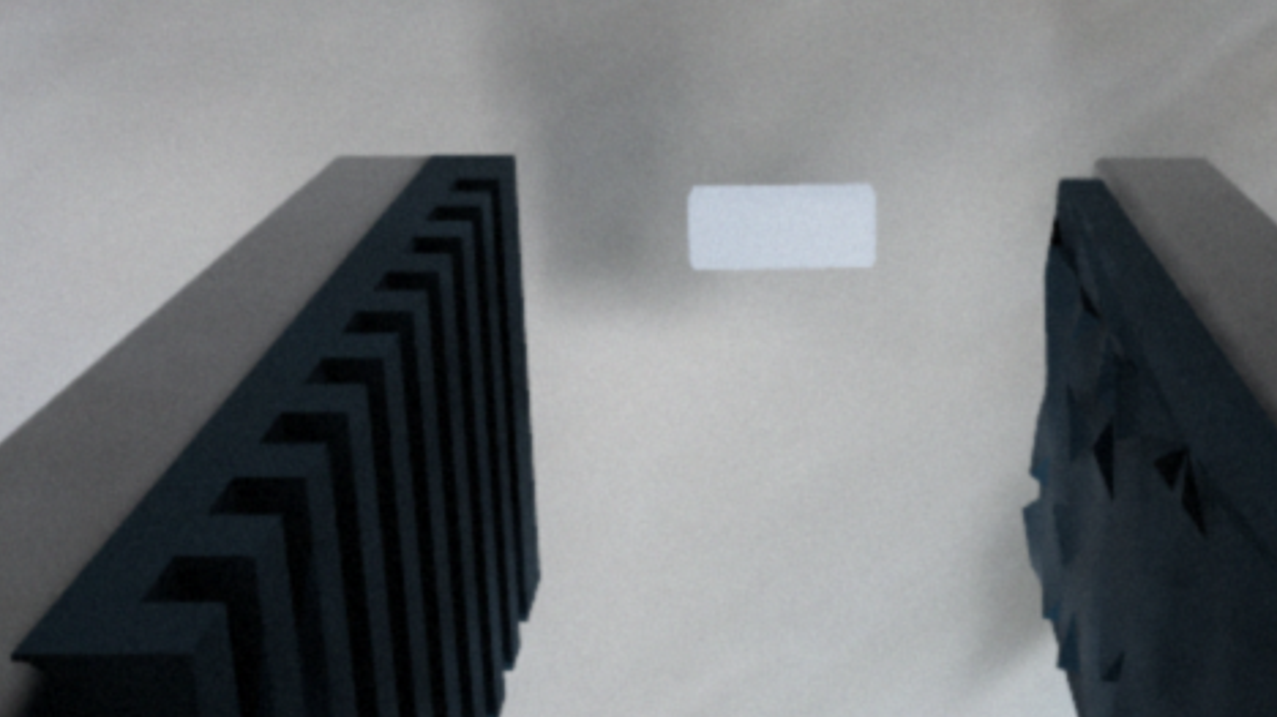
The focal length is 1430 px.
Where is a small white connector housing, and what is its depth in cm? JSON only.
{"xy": [732, 216], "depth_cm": 9.1}
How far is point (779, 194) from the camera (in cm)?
9.1
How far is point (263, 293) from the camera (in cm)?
5.3
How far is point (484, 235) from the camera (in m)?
0.063
